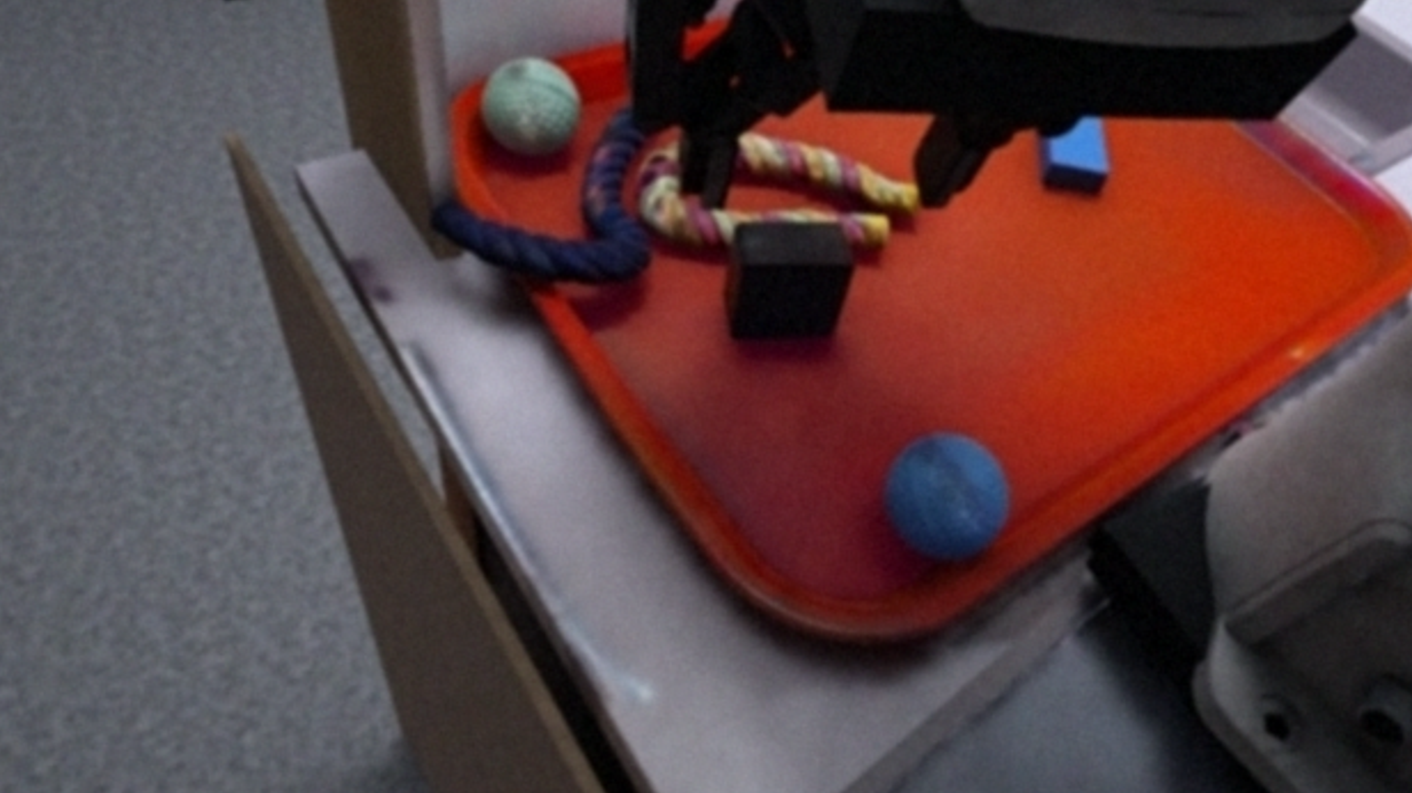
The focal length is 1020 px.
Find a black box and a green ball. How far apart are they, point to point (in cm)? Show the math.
Black box: at (812, 285), depth: about 37.6 cm
Green ball: at (528, 88), depth: about 41.1 cm
Gap across the image: about 14.0 cm
Depth gap = 41.1 - 37.6 = 3.5 cm
Total distance = sqrt(gap across the image^2 + depth gap^2) = sqrt(14.0^2 + 3.5^2) = 14.4 cm
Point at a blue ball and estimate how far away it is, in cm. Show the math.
Pixel: (931, 496)
Edges: (946, 433), (946, 558)
Size in the image = 558 - 433 = 125 px
True size: about 3.9 cm
Depth = focal length * true size / size in the image = 1020 * 3.9 / 125 = 31.8 cm
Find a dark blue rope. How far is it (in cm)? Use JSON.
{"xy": [523, 253], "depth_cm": 36.1}
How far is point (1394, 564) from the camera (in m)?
0.262
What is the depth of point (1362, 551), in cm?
26.3
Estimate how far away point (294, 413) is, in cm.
116.0
